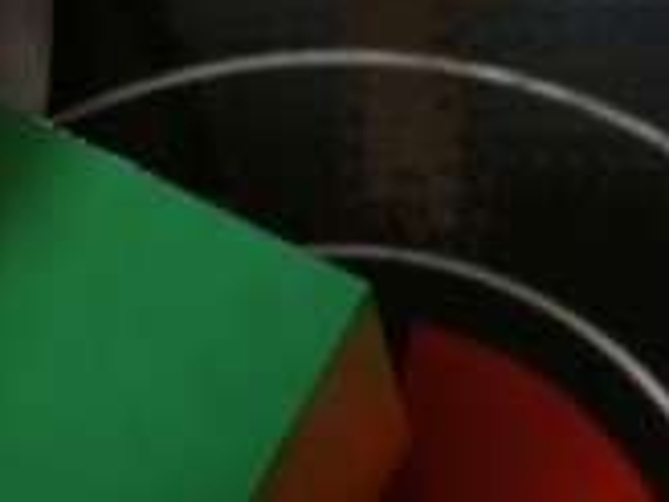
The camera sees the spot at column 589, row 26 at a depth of 7 inches.
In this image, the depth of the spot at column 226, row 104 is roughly 7 inches.
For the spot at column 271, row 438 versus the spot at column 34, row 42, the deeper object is the spot at column 34, row 42.
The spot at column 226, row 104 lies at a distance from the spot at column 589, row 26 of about 1 inch.
